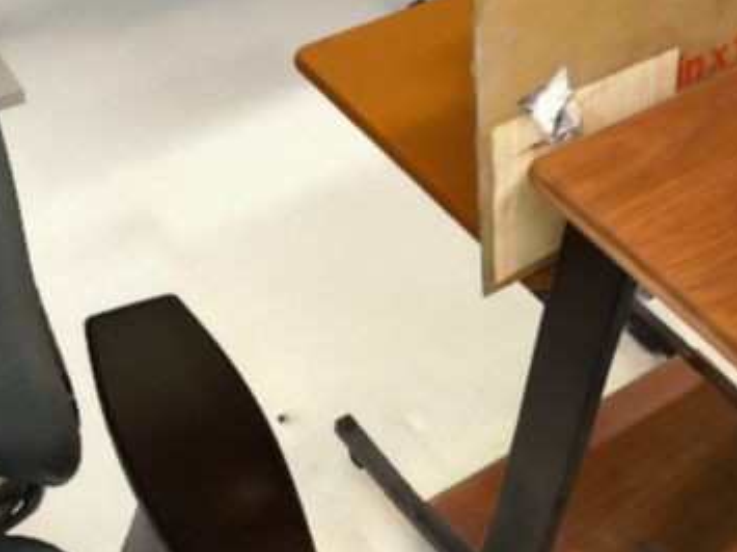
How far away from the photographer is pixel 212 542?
0.69m

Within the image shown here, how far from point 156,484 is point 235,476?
46 millimetres

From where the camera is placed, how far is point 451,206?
1.19 metres

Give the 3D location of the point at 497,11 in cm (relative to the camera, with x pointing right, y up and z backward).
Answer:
(9.9, 20.5, -96.0)

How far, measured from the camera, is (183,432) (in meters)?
0.73

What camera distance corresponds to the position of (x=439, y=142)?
1.24 meters

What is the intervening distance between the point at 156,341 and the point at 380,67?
24.48 inches

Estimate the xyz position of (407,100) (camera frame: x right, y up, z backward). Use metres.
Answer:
(0.041, 0.182, -1.287)

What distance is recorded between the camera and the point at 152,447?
72.2 cm

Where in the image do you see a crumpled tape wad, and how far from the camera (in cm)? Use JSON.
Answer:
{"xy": [557, 125], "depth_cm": 103.5}

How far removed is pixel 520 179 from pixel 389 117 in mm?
255

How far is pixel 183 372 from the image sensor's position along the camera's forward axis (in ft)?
2.50

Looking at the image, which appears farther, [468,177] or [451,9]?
[451,9]

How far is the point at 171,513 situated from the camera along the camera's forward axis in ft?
2.28

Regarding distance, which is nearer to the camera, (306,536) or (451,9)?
(306,536)

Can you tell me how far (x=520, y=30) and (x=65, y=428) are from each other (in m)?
0.47

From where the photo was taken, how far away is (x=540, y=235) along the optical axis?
1097mm

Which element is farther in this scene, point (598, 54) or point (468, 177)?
point (468, 177)
